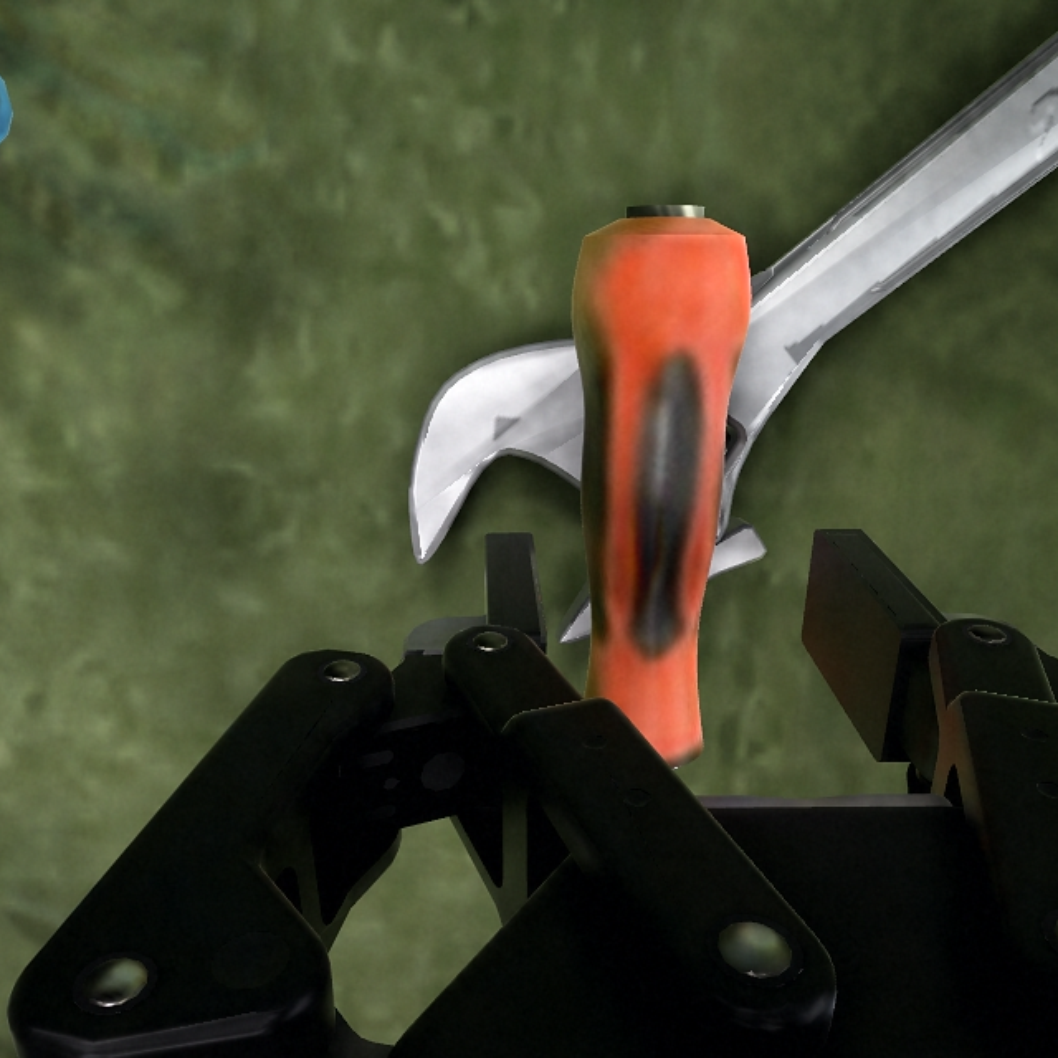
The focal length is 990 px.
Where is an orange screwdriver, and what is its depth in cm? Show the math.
Pixel: (640, 296)
Edge pixels: (580, 486), (722, 486)
Span in pixels = 722 − 580 = 142 px
Physical span ≈ 2.6 cm
Distance from the camera = focal length × physical span ÷ span in pixels = 990 × 2.6 ÷ 142 = 18.1 cm
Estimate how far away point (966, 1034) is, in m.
0.074
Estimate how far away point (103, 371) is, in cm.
21.1
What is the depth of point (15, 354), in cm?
21.1
